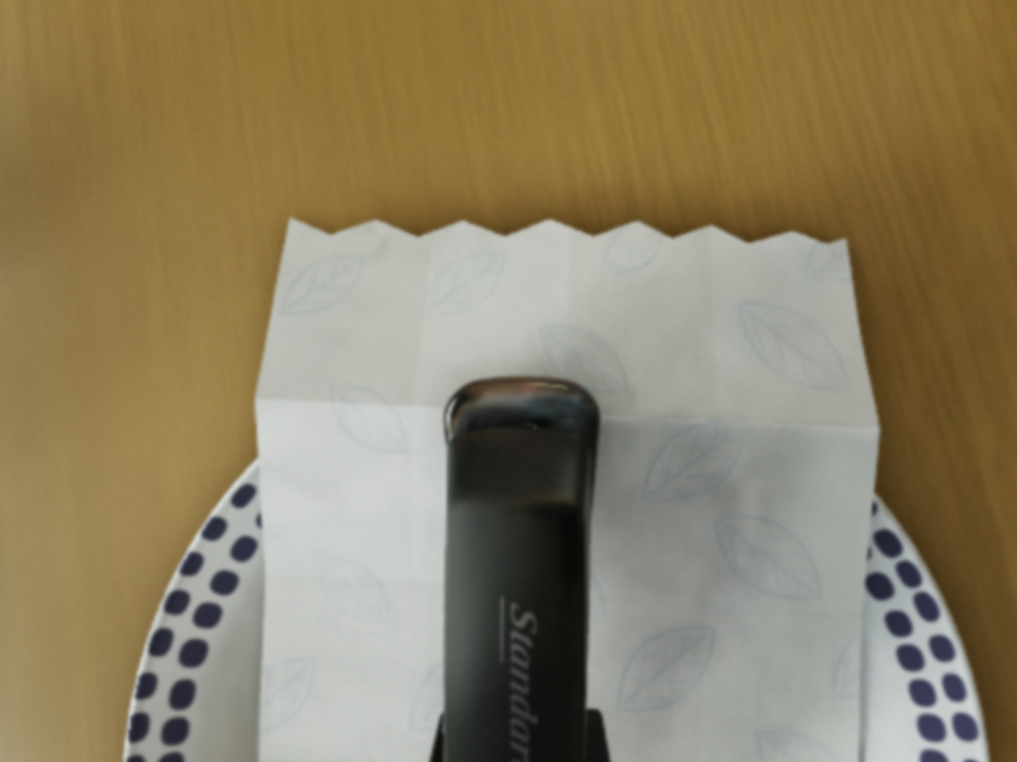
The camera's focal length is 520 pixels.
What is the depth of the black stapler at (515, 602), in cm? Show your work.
True size ≈ 2.8 cm
Opposite edges: (444, 602), (588, 604)
Apparent size = √((588 - 444)² + (604 - 602)²) = 144 px
Distance = focal length × true size / apparent size = 520 × 2.8 / 144 = 10.1 cm
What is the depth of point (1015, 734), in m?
0.170
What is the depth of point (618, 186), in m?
0.193
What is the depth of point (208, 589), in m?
0.169
